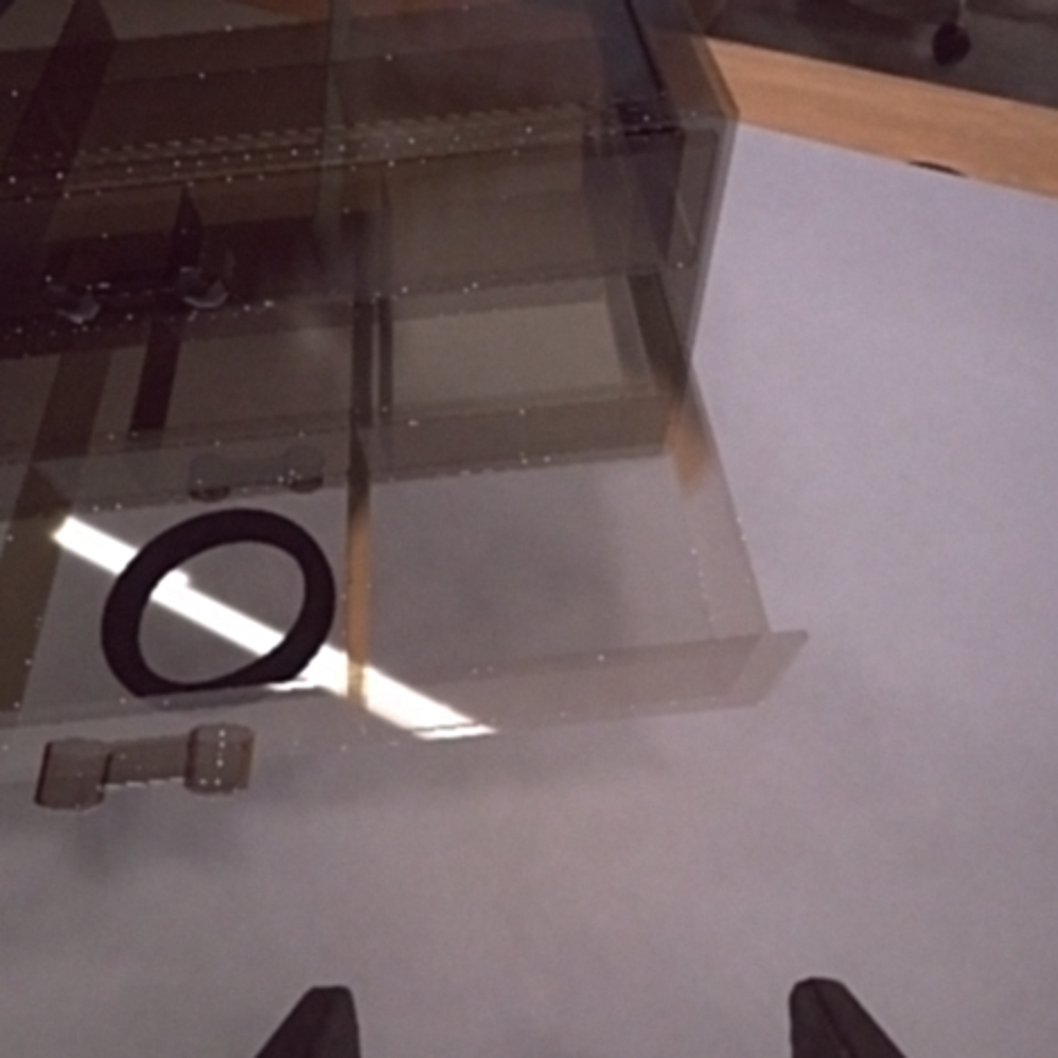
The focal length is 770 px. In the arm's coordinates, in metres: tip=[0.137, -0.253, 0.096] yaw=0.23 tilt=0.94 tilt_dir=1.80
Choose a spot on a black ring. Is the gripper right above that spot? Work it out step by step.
Black ring: at (312, 560)
Going straight down, the gripper lands at: (565, 1013)
Gap right in the image ≈ -0.050 m
Gap up in the image ≈ 0.081 m
Image right, in the arm's axes = (cos(yaw), sin(yaw)) = (cos(0.23), sin(0.23)) = (0.974, 0.228)
Image up, in the arm's axes = (-sin(yaw), cos(yaw)) = (-0.228, 0.974)
Move = gap right × image right + gap up × image up = -0.050 × (0.974, 0.228) + 0.081 × (-0.228, 0.974) = (-0.067, 0.067) m
New position = tip + move = (0.137, -0.253) + (-0.067, 0.067) = (0.070, -0.186) m
Distance to move = √((-0.067)² + 0.067²) = 0.095 m
Lined up (within 0.02 m)? 0.095 ≥ 0.02, so no
